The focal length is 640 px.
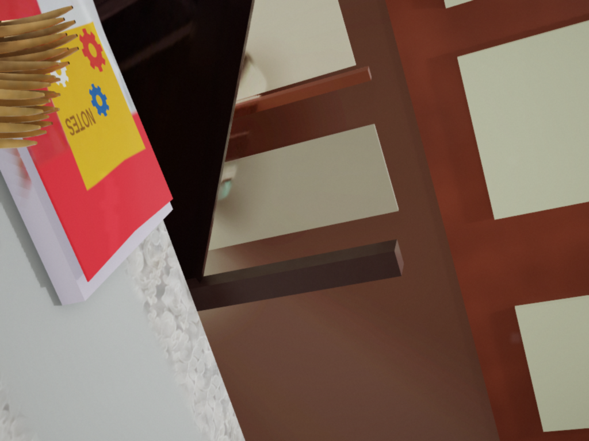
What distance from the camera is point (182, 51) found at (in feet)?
2.223

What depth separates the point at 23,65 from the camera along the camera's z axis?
0.839 feet

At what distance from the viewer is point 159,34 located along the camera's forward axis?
673 millimetres

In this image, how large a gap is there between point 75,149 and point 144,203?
96mm

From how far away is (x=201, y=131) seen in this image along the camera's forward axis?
71.5 centimetres

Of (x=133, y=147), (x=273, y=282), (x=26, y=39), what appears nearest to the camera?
(x=26, y=39)

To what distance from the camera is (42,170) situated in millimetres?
468

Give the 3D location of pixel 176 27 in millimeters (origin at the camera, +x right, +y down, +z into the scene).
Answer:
(-122, -201, 667)

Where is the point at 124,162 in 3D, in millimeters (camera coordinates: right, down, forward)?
(-151, -51, 572)

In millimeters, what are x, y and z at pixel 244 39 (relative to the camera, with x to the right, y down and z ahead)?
(-45, -165, 586)

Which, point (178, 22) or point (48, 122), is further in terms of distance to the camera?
point (178, 22)

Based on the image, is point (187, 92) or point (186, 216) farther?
point (186, 216)

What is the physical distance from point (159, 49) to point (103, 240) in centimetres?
25.5

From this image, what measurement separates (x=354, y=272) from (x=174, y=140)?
25.0 cm

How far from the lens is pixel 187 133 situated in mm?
719

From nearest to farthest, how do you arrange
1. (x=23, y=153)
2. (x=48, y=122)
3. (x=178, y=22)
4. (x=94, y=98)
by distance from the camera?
(x=48, y=122) < (x=23, y=153) < (x=94, y=98) < (x=178, y=22)

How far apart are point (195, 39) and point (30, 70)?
1.400ft

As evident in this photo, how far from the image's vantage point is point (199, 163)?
733 mm

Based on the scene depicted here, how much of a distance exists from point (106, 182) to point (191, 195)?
8.42 inches

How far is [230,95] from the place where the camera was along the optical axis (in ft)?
2.073

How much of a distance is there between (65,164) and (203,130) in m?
0.238

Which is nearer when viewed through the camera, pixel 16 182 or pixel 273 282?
pixel 16 182

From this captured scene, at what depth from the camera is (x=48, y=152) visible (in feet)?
1.571
